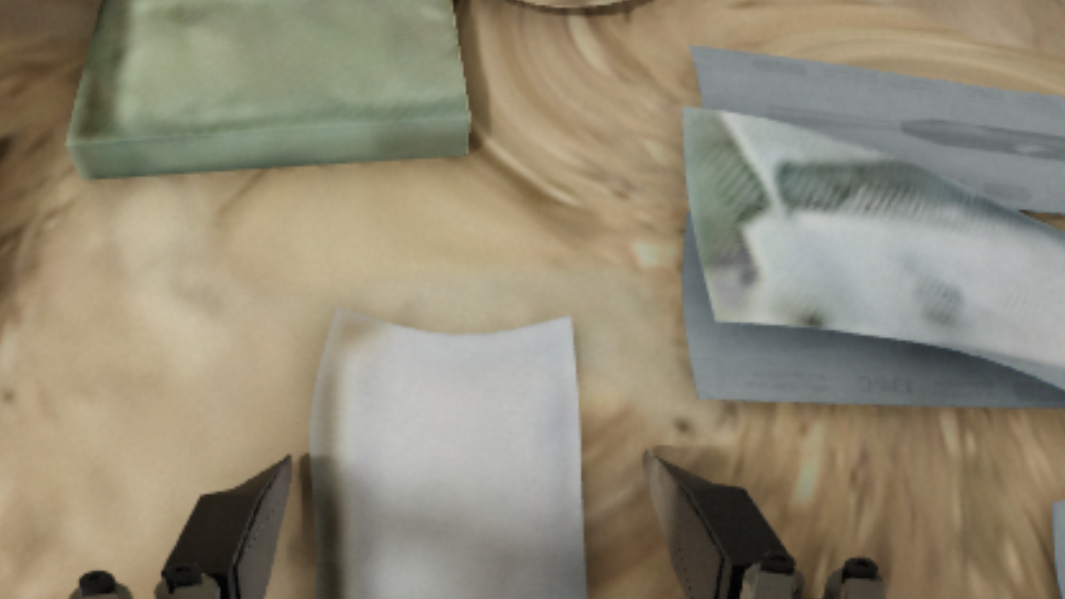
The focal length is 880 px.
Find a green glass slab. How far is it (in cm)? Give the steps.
Location: (377, 26)
Edge pixels: (82, 71), (457, 47)
Size in pixels = sqrt((457 - 82)**2 + (71 - 47)**2) = 376 px
Physical size ~ 11.1 cm
Distance from the camera = focal length * physical size / size in pixels = 880 * 11.1 / 376 = 26.0 cm
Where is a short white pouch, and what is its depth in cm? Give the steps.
Location: (454, 428)
Edge pixels: (312, 496), (581, 496)
Size in pixels = 581 - 312 = 269 px
Physical size ~ 5.9 cm
Distance from the camera = focal length * physical size / size in pixels = 880 * 5.9 / 269 = 19.3 cm
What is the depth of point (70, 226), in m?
0.23
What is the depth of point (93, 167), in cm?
23.5
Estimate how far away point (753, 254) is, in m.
0.21
